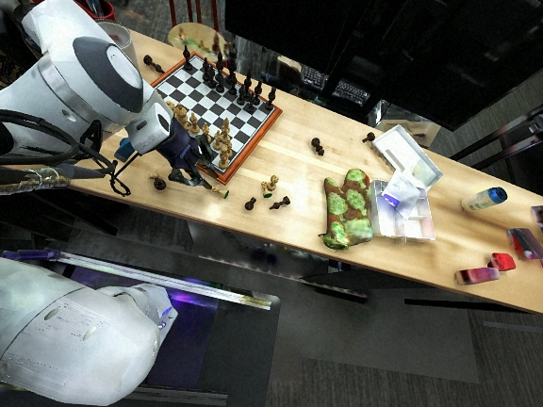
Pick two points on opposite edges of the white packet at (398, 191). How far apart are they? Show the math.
Physical size ≈ 12.4 cm
Opposite edges: (388, 181), (413, 206)
Size in pixels = √((413 − 388)² + (206 − 181)²) = 35 px
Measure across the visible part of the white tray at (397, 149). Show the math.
Physical size ≈ 29.0 cm
Opposite edges: (384, 132), (432, 185)
Size in pixels = √((432 − 384)² + (185 − 132)²) = 72 px
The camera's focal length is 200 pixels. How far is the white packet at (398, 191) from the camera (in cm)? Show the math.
Distance = focal length × physical size / size in pixels = 200 × 12.4 / 35 = 70.9 cm
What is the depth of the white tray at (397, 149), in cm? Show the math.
Distance = focal length × physical size / size in pixels = 200 × 29.0 / 72 = 80.6 cm
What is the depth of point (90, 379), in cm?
21.5
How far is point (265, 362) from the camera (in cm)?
62.8
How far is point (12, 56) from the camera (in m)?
0.482
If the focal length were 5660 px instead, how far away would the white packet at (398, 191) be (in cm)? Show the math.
Distance = focal length × physical size / size in pixels = 5660 × 12.4 / 35 = 2005.3 cm
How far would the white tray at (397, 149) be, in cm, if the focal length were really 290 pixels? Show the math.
Distance = focal length × physical size / size in pixels = 290 × 29.0 / 72 = 116.8 cm
